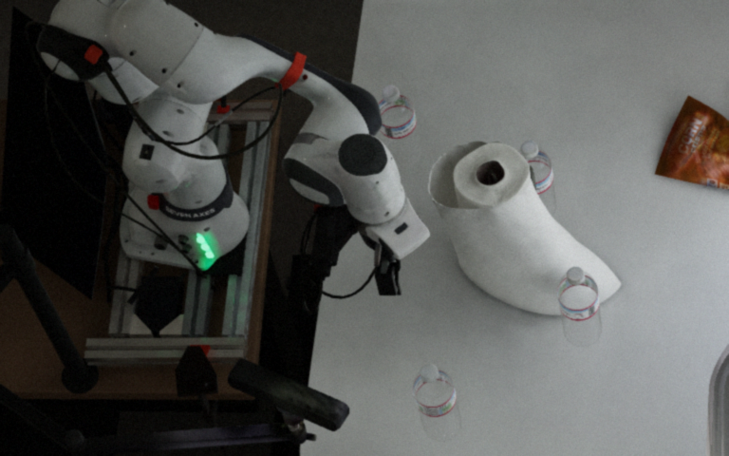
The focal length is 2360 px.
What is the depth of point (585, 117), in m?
4.056
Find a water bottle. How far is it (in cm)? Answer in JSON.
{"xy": [586, 313], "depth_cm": 372.9}
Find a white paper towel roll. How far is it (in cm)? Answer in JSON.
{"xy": [511, 268], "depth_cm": 376.3}
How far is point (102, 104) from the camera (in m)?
4.237
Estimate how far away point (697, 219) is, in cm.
392.3
